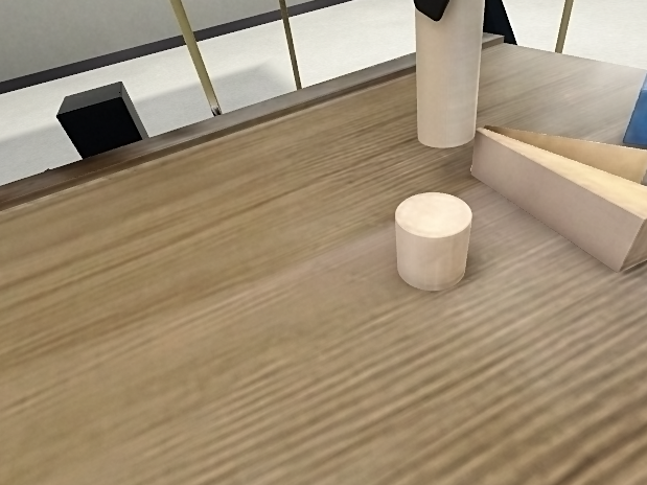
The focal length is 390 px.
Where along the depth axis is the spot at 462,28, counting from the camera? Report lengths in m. 0.164 m
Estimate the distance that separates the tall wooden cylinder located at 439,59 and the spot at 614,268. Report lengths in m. 0.112 m
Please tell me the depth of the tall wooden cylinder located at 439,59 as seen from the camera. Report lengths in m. 0.173 m
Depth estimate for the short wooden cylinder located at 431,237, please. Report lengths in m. 0.143 m
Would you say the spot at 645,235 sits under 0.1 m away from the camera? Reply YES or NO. NO
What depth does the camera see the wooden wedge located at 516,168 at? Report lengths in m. 0.184 m
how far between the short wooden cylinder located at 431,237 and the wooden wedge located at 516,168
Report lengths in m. 0.074 m
